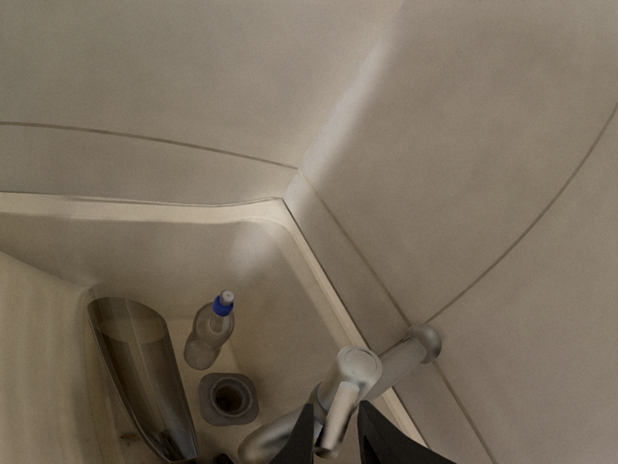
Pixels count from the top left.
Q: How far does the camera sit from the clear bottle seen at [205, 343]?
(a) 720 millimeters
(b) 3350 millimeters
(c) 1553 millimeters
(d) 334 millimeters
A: (d) 334 millimeters
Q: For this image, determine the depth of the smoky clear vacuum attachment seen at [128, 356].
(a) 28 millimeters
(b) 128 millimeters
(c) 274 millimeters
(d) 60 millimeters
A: (c) 274 millimeters
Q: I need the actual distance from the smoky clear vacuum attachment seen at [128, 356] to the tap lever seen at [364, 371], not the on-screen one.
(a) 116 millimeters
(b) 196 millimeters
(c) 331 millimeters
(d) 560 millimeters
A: (c) 331 millimeters
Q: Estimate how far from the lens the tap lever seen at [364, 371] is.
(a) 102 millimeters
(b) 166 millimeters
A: (a) 102 millimeters
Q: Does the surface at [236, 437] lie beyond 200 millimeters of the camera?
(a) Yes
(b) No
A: (a) Yes
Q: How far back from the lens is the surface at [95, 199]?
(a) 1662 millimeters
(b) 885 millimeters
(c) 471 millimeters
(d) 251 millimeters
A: (d) 251 millimeters
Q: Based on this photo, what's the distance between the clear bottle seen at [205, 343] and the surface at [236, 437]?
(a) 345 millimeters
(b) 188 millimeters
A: (b) 188 millimeters
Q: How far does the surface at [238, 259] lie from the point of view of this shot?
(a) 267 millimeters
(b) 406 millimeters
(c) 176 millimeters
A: (b) 406 millimeters
